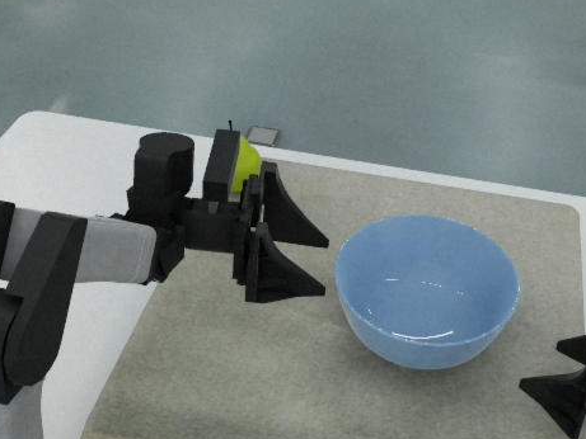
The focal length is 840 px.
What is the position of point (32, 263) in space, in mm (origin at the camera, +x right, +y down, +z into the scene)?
(-183, 31, 599)

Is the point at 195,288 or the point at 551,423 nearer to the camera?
the point at 551,423

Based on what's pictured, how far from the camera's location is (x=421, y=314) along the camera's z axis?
964mm

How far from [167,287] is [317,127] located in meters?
1.728

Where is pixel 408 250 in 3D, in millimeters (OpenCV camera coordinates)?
(138, 37, 992)

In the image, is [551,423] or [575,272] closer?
[551,423]

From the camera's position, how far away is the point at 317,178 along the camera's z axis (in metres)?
1.161

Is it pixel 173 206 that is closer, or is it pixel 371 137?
pixel 173 206

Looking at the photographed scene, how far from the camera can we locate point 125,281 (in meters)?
0.785

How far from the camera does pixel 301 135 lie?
2638 mm

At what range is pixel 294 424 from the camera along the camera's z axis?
0.856 m

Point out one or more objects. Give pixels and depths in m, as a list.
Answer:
- blue bowl (413,321): 0.956 m

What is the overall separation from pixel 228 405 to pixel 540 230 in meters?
0.478

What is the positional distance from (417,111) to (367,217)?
172.1 centimetres

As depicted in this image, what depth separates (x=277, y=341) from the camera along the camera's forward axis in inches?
36.93

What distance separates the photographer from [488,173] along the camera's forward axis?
250.3cm

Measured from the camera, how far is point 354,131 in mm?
2659

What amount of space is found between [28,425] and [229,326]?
12.90 inches
